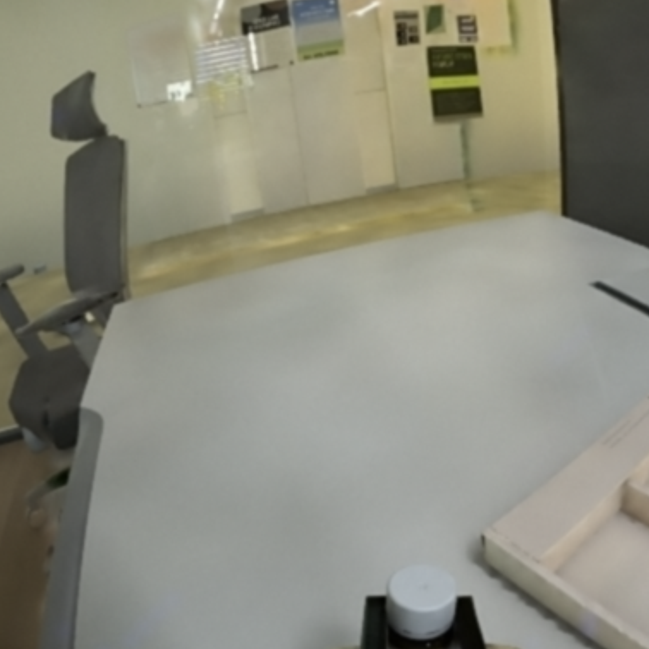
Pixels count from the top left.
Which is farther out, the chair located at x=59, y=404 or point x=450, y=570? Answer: The farther one is the chair located at x=59, y=404.
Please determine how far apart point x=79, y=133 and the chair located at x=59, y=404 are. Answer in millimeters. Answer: The distance is about 654 mm.
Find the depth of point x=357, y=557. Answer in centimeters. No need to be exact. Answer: 30 cm from the camera.
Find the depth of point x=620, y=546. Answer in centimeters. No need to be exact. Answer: It's roughly 25 cm from the lens.
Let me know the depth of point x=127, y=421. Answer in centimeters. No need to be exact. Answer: 48 cm.
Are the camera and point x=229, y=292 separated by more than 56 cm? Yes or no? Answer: Yes.
